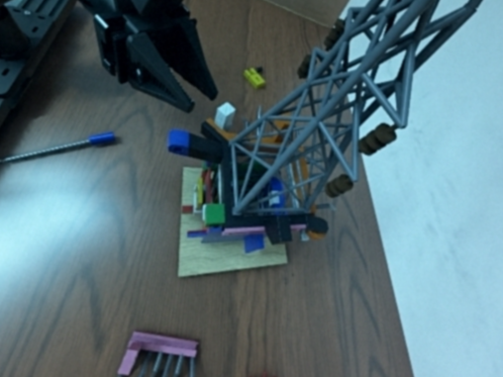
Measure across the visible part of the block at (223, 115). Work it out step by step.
True size ≈ 3.1 cm
Edges: (220, 128), (228, 103)
Size in pixels = √((228 − 220)² + (128 − 103)²) = 26 px
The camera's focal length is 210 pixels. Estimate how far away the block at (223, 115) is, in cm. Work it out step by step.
Depth = focal length × true size / size in pixels = 210 × 3.1 / 26 = 25.0 cm
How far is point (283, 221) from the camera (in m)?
0.19
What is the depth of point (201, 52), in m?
0.25
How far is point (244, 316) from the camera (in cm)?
35.2
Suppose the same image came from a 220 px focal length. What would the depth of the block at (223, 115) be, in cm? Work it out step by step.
Depth = focal length × true size / size in pixels = 220 × 3.1 / 26 = 26.2 cm
